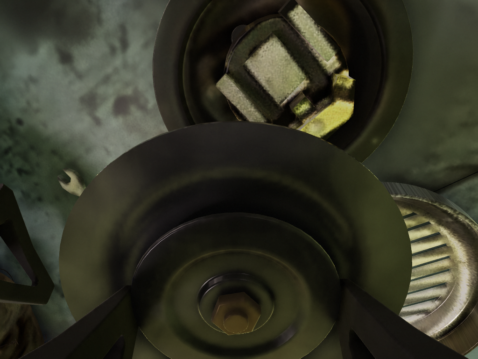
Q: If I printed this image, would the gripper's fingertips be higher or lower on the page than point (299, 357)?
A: higher
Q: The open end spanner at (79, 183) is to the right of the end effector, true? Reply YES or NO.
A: NO
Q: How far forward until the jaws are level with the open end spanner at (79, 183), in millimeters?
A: 123
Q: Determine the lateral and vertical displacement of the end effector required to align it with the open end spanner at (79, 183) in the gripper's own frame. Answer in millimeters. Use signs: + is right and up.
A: [-106, -19]
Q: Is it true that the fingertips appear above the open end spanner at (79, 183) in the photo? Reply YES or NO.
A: NO
